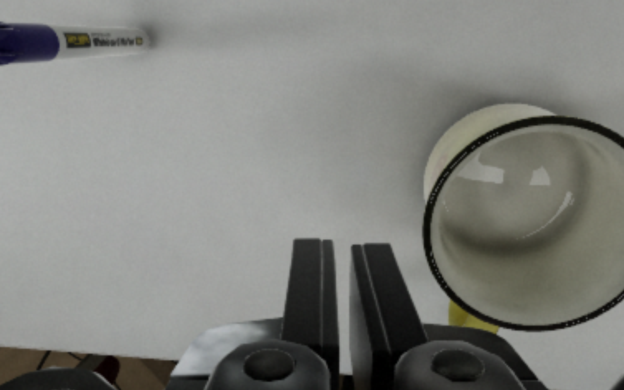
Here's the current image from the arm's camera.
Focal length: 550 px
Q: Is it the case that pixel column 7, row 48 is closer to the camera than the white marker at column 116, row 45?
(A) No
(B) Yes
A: B
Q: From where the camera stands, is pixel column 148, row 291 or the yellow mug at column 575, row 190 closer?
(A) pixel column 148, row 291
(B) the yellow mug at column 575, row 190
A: B
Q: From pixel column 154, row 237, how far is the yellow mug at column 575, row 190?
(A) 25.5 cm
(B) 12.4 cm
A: A
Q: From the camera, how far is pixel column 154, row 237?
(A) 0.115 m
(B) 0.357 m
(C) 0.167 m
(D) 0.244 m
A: B
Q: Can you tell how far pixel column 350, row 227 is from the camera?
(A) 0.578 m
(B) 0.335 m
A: B
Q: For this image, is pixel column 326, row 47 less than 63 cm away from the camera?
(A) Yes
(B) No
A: A
